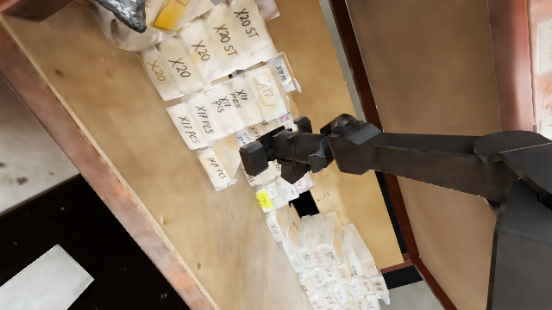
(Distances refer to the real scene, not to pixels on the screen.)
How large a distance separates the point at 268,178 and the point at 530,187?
1.954 feet

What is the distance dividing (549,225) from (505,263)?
0.023 meters

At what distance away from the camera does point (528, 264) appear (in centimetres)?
8.1

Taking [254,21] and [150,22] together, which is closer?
[150,22]

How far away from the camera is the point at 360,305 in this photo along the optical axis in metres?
0.846

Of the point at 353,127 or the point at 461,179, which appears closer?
the point at 461,179

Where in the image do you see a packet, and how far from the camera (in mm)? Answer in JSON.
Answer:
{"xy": [366, 255], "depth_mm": 777}

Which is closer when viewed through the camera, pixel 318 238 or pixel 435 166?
pixel 435 166

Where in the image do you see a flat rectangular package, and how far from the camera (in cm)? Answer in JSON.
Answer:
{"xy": [273, 217], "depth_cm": 69.3}

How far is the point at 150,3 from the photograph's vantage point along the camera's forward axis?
0.285 meters

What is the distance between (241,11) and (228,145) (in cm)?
28.8

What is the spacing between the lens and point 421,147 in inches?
8.21

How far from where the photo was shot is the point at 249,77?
37.7 cm

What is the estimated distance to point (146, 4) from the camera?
286 mm

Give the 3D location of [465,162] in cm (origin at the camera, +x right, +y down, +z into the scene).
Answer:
(14.9, 0.6, 17.3)

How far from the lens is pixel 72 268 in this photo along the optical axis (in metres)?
0.364

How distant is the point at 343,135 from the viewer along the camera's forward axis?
303 mm

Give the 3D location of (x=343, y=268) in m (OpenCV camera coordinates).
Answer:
(0.237, 0.397, 0.766)
